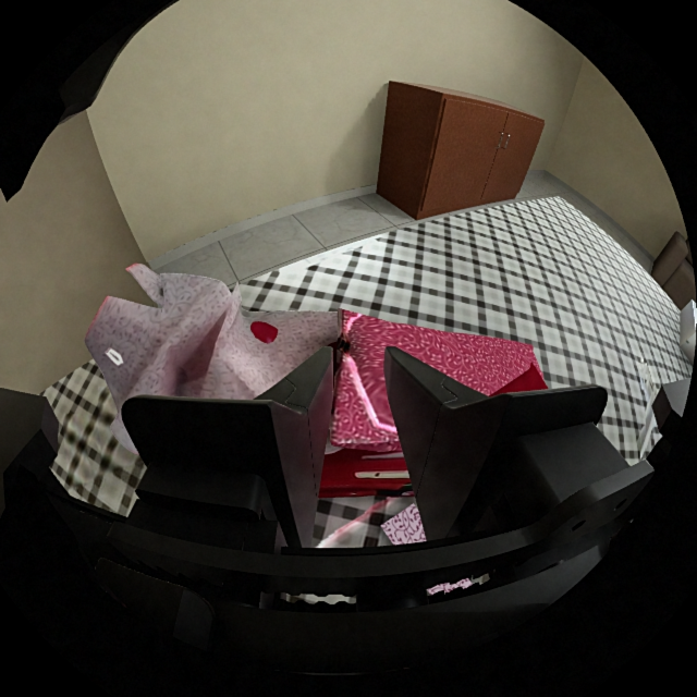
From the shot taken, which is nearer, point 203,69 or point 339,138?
point 203,69

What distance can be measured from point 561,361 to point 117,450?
491 mm

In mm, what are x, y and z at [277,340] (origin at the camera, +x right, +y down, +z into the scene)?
(-57, -7, 226)

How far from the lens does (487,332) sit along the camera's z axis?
299 mm

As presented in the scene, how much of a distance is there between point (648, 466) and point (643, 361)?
0.50 m

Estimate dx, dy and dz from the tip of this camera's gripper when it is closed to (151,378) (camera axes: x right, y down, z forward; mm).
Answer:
(-126, 14, 37)

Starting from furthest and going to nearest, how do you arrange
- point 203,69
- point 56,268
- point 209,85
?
1. point 209,85
2. point 203,69
3. point 56,268

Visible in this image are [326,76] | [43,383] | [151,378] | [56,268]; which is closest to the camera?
[151,378]

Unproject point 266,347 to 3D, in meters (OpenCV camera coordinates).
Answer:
(-0.065, 0.000, 0.222)

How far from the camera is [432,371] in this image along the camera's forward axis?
0.08 m

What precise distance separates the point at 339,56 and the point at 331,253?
1.60m

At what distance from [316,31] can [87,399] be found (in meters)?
1.78

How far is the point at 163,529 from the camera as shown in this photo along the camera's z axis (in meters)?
0.04

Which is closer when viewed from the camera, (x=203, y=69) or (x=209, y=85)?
(x=203, y=69)

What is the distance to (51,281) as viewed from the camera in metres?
0.34

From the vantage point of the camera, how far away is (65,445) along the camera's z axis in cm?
19.2

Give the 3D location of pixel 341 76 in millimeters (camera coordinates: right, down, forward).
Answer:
(-40, -1525, 1119)

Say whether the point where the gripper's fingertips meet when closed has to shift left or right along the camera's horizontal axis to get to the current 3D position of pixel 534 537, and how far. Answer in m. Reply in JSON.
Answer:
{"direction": "right", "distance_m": 0.022}

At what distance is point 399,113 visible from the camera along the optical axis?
1.35m

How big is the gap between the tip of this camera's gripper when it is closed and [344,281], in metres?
0.23

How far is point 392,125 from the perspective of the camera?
4.747 ft

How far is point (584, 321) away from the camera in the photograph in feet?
1.06

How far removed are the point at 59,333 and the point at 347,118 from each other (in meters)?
1.79

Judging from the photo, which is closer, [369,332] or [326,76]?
[369,332]

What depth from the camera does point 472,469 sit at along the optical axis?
0.161 feet

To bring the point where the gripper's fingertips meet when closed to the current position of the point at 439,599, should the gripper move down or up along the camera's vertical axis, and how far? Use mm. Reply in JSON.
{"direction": "down", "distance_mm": 45}

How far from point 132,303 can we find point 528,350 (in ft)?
1.05
